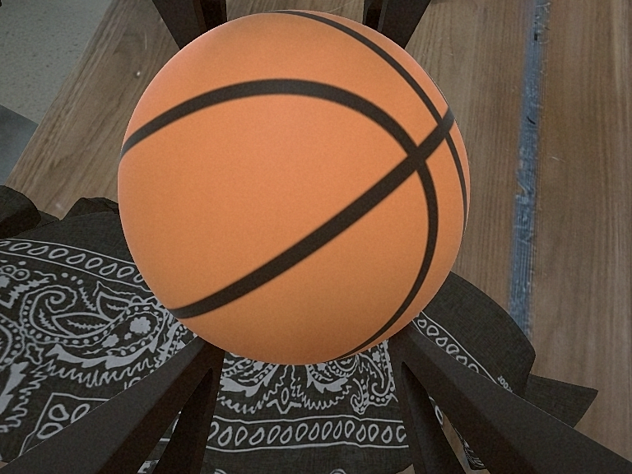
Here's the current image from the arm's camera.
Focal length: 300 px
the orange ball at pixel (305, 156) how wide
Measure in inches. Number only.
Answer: 3.4
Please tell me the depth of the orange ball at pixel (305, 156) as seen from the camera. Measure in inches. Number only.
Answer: 2.3
